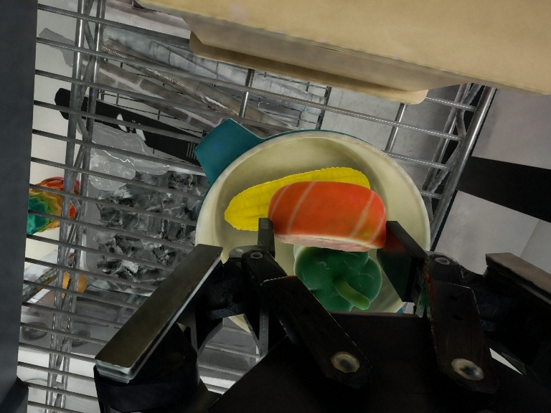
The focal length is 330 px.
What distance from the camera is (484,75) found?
0.379 ft

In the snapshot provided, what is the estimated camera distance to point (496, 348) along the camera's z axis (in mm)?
122

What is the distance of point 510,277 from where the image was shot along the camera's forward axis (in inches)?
4.58

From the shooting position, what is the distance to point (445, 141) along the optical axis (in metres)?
0.254

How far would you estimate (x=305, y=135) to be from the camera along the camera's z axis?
16.5cm

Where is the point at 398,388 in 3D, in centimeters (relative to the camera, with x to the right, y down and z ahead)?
(2.7, 4.0, 7.6)

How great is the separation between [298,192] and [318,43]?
0.216 feet

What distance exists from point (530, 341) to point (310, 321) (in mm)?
82

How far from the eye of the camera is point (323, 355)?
0.076 meters

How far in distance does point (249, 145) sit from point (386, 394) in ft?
0.413

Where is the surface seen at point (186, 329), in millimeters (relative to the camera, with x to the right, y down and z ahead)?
(-27, 38, 99)

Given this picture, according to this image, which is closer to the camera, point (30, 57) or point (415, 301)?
point (415, 301)

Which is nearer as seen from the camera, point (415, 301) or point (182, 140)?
point (415, 301)

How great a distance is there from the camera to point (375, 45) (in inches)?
4.39

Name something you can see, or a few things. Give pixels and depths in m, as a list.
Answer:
- toy sushi [341,210]: 0.151 m

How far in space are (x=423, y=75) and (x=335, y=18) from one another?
0.236ft

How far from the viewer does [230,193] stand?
22.8cm

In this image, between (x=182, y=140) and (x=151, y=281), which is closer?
(x=182, y=140)
